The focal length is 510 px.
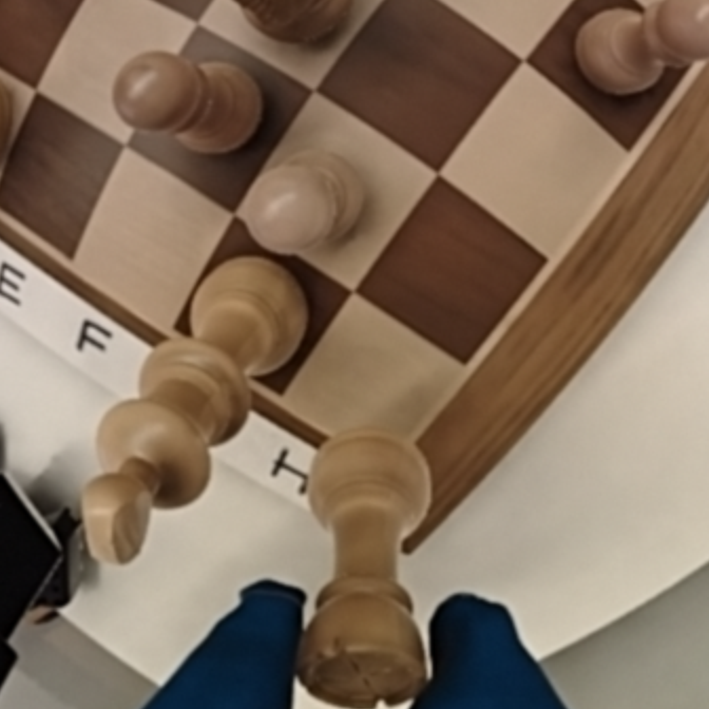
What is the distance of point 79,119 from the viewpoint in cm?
12.5

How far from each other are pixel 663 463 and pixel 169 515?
200 mm

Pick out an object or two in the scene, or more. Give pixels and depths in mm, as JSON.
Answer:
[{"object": "light tan rook", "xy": [357, 482], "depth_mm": 95}, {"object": "light tan king", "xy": [180, 374], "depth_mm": 87}]

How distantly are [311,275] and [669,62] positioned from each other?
10.6 centimetres

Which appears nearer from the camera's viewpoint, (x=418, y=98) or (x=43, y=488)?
(x=418, y=98)

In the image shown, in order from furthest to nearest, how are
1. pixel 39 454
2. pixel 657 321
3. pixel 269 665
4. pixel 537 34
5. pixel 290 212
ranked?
pixel 39 454, pixel 657 321, pixel 537 34, pixel 290 212, pixel 269 665

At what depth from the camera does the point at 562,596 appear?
0.20 meters

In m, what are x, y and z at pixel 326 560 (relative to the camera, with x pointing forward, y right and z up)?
(0.195, -0.012, -0.083)

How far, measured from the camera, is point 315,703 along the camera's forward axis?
241 mm

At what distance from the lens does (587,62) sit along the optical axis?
0.11 meters

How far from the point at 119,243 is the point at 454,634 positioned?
0.439 ft

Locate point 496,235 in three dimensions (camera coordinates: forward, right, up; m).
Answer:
(0.133, 0.039, 0.033)

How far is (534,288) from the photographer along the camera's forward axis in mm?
138

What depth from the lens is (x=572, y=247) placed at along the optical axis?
13.3cm

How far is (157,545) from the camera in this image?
199 millimetres

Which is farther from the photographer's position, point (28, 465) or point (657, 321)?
point (28, 465)

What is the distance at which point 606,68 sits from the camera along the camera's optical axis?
0.332ft

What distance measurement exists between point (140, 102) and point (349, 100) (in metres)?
0.06
